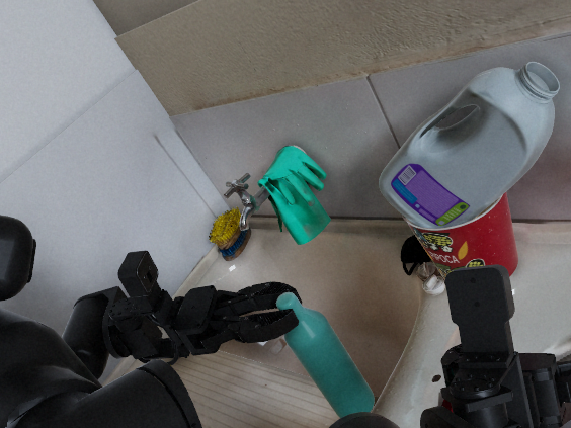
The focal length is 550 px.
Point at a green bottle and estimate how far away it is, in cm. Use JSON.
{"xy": [351, 395], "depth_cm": 78.0}
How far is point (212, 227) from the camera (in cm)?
141.9
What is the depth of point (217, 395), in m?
1.099
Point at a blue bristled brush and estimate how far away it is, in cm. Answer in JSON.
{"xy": [242, 244], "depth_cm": 137.4}
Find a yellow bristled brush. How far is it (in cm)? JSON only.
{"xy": [230, 232], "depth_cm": 135.5}
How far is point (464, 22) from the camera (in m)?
0.754
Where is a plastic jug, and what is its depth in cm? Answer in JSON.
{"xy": [483, 166], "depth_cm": 74.7}
